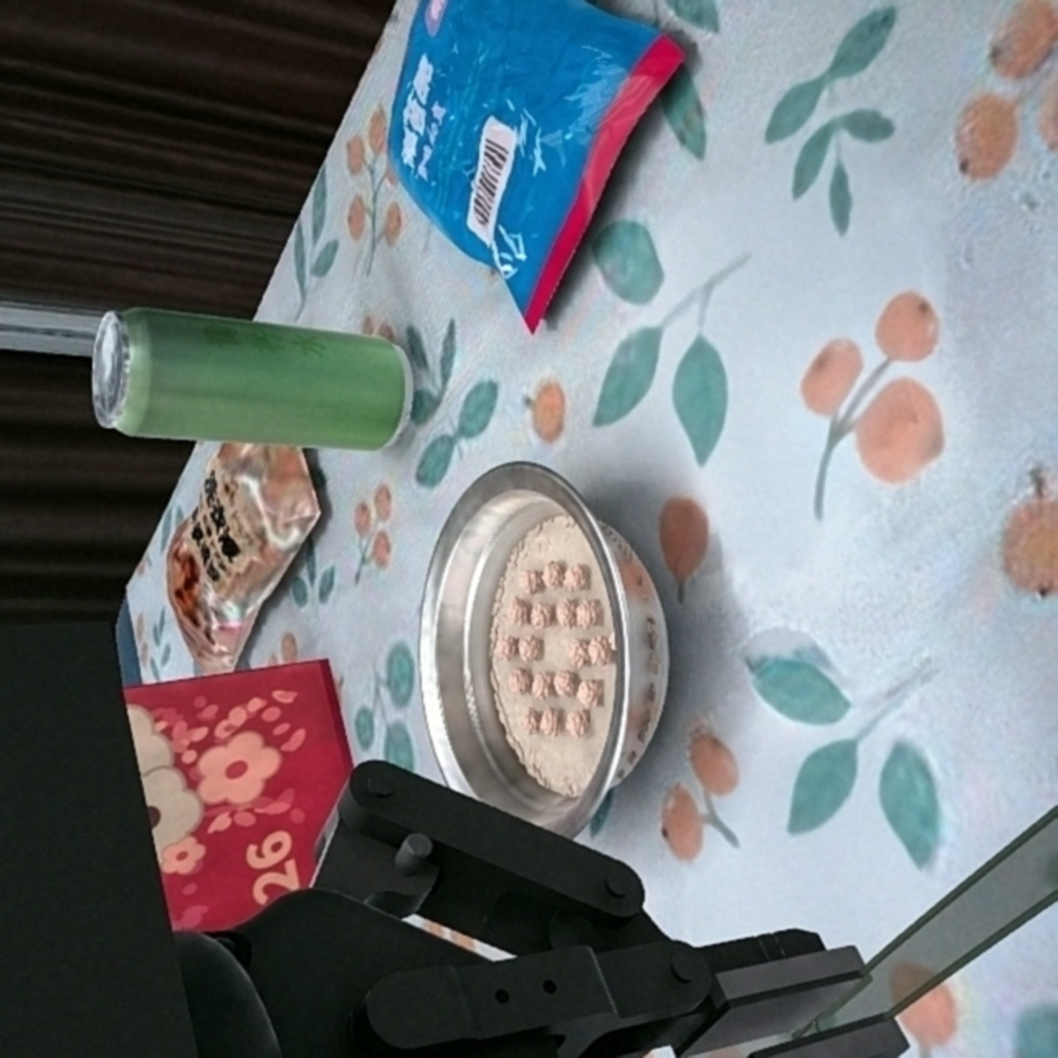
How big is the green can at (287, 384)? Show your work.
True span ≈ 14.1 cm
Endpoints: (92, 367), (413, 396)
Span in the image = √((413 - 92)² + (396 - 367)²) = 322 px
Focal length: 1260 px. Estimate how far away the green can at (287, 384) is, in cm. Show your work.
Depth = focal length · true span / span in the image = 1260 · 14.1 / 322 = 55.2 cm
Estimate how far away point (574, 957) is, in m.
0.214
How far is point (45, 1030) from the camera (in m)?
0.116
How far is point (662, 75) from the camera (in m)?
0.425
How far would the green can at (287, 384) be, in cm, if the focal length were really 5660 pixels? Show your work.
Depth = focal length · true span / span in the image = 5660 · 14.1 / 322 = 247.8 cm
